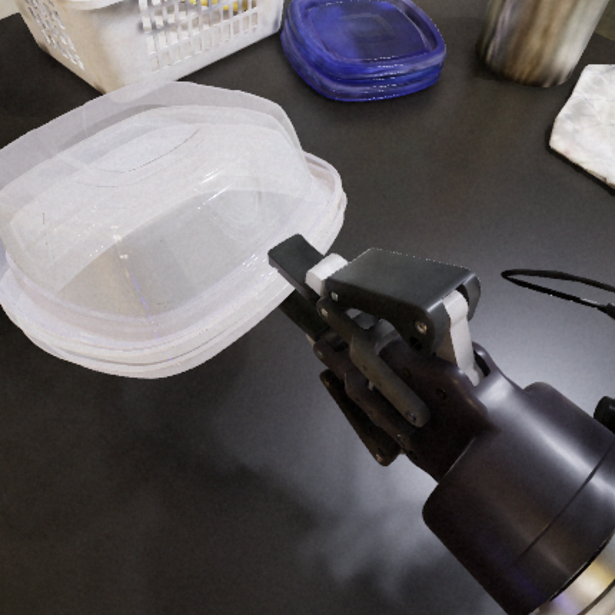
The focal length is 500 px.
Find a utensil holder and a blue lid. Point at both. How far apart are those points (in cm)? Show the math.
Utensil holder: at (557, 23), depth ≈ 56.4 cm
Blue lid: at (369, 22), depth ≈ 60.9 cm
Offset in the image plane ≈ 21.0 cm
Depth offset = 60.9 - 56.4 = 4.5 cm
Total distance = sqrt(offset in the image plane^2 + depth offset^2) = sqrt(21.0^2 + 4.5^2) = 21.5 cm
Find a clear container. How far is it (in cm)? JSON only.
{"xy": [209, 175], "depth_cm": 21.8}
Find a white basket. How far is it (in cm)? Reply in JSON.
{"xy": [112, 59], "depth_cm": 47.4}
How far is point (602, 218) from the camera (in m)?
0.511
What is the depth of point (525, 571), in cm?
16.0
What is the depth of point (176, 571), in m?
0.296
